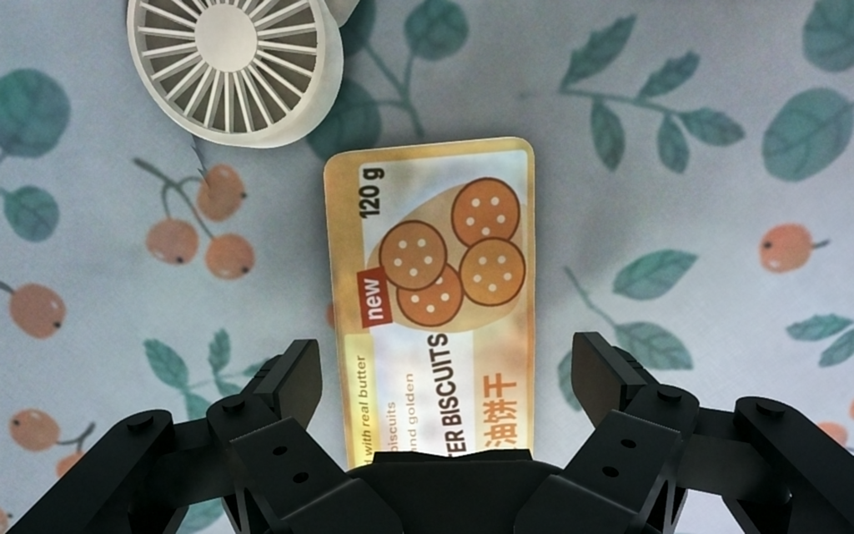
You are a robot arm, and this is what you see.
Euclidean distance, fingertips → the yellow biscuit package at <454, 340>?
10 mm
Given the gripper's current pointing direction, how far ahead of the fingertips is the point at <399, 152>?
16 mm
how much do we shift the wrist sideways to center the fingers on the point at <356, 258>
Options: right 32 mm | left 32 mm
left 32 mm
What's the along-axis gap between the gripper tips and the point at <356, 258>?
12 mm
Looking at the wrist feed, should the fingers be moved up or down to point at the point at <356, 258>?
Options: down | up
up
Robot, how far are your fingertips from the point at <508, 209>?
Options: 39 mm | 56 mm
56 mm
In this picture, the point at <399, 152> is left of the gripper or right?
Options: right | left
left
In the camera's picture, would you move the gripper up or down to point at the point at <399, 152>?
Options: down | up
up
